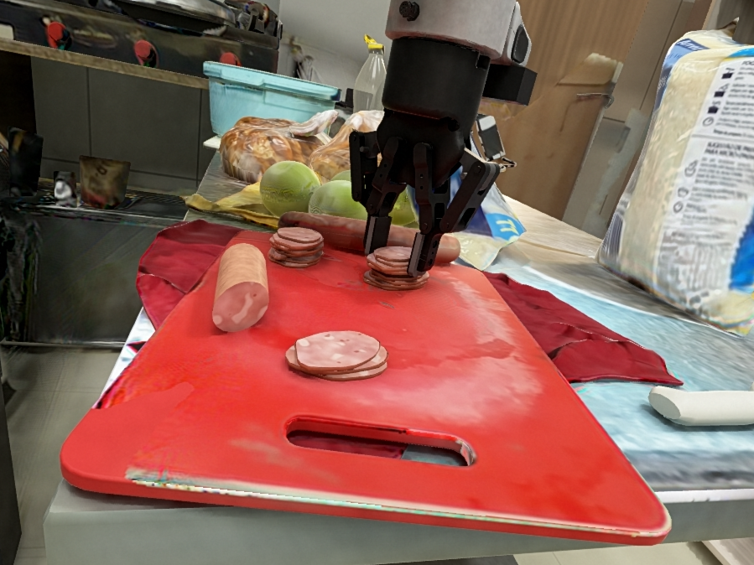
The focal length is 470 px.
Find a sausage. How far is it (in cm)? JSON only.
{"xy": [236, 283], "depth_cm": 27.5}
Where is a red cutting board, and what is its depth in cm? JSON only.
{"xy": [522, 432], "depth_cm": 24.8}
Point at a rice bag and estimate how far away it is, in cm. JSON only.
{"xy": [706, 125], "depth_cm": 51.3}
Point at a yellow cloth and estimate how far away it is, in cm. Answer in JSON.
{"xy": [234, 206], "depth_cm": 59.3}
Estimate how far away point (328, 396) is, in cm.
24.5
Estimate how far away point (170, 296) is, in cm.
33.7
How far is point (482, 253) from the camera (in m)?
0.564
